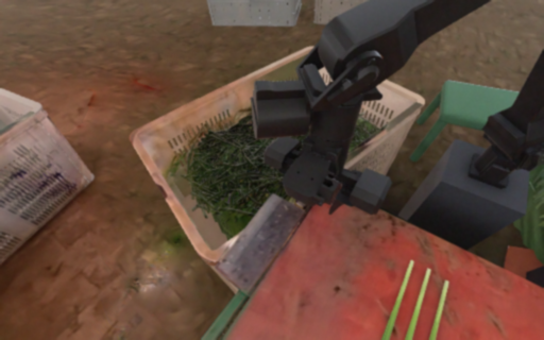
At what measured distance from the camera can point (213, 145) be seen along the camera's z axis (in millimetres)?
775

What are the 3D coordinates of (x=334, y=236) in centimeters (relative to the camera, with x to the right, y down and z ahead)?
(11.1, 11.9, 43.1)

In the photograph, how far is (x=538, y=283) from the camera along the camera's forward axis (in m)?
0.65

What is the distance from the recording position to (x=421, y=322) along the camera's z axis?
1.140ft

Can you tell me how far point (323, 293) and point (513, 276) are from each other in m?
0.30

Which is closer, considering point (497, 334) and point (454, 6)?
point (454, 6)

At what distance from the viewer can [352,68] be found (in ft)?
0.70

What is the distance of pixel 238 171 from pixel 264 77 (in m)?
0.36

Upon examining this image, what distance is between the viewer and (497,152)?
0.44 meters

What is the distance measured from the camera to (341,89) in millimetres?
226

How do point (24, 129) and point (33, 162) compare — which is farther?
point (33, 162)

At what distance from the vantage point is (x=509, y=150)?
0.39 meters

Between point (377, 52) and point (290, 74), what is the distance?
28.66 inches

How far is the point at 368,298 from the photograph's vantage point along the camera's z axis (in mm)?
370

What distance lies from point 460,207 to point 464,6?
43.9cm

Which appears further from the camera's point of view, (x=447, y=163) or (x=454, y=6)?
(x=447, y=163)

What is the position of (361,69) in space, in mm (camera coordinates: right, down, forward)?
(80, -89, 214)
